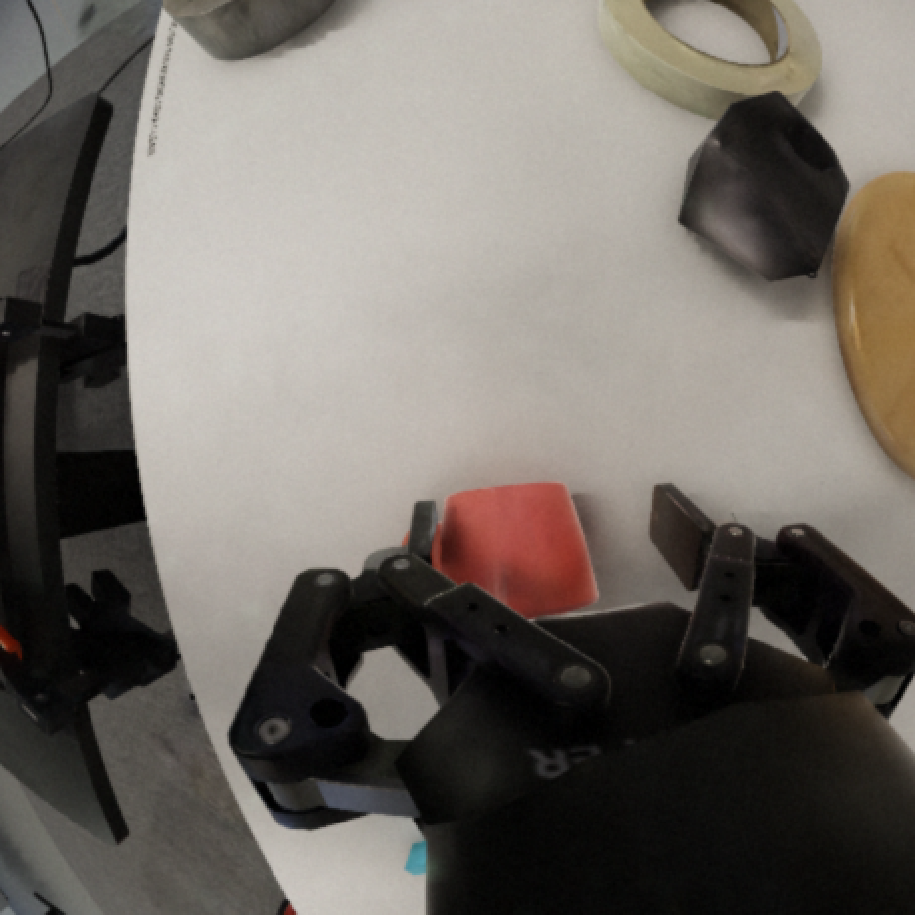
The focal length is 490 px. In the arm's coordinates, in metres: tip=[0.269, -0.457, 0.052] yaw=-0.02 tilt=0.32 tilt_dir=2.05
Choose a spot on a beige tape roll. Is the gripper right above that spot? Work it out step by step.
Beige tape roll: at (758, 4)
Where the gripper would land: (541, 500)
Error right in the image ≈ 0.145 m
Error up in the image ≈ 0.243 m
Image right, in the arm's axes = (cos(yaw), sin(yaw)) = (cos(-0.02), sin(-0.02)) = (1.000, -0.020)
Image up, in the arm's axes = (-sin(yaw), cos(yaw)) = (0.020, 1.000)
Move = error right × image right + error up × image up = 0.145 × (1.000, -0.020) + 0.243 × (0.020, 1.000) = (0.150, 0.240) m
Target = tip + move = (0.269, -0.457) + (0.150, 0.240) = (0.419, -0.217) m
Distance to move = √(0.150² + 0.240²) = 0.283 m
Lined up (within 0.02 m)? 0.283 ≥ 0.02, so no
